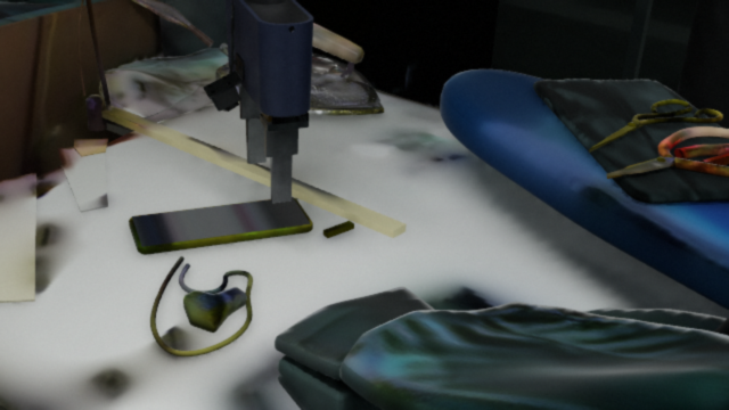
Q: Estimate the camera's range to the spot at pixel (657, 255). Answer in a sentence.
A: The z-distance from the camera to the spot at pixel (657, 255) is 73.5 cm.
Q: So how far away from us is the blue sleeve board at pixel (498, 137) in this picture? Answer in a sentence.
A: Measured from the camera, the blue sleeve board at pixel (498, 137) is 89.6 cm away.
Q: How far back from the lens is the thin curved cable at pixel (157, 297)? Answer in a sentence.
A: The z-distance from the camera to the thin curved cable at pixel (157, 297) is 82.8 cm.
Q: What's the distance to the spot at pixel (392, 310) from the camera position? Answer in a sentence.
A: Seen from the camera, the spot at pixel (392, 310) lies at a depth of 73.4 cm.
